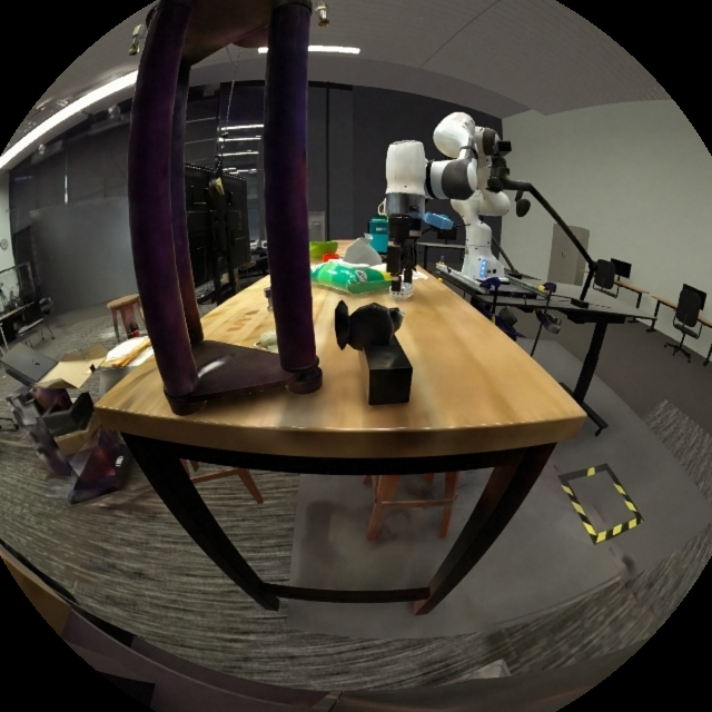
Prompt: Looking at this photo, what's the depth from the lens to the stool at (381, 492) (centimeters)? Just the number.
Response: 89.5

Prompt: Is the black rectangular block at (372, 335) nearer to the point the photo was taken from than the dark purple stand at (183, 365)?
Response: no

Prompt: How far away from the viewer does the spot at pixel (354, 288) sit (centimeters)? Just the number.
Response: 65.2

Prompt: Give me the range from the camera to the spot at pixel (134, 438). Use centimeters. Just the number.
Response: 28.3

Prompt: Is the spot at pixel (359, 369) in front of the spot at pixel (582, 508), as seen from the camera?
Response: yes

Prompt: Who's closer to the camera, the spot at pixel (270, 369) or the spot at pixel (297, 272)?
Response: spot at pixel (297, 272)

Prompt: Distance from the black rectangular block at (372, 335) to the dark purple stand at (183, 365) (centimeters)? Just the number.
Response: 19.4

